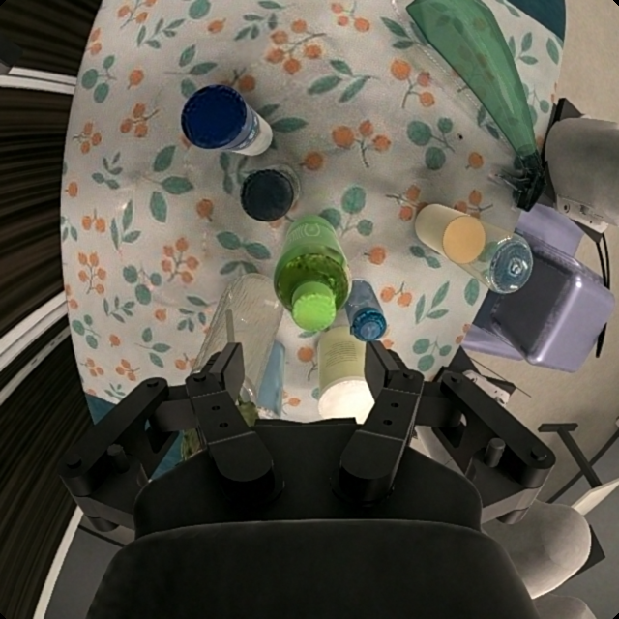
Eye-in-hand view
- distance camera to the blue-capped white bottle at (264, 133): 26.4 centimetres
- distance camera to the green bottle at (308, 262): 21.1 centimetres
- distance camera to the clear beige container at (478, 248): 22.4 centimetres
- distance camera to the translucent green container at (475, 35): 18.4 centimetres
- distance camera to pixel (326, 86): 28.9 centimetres
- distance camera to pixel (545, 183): 30.4 centimetres
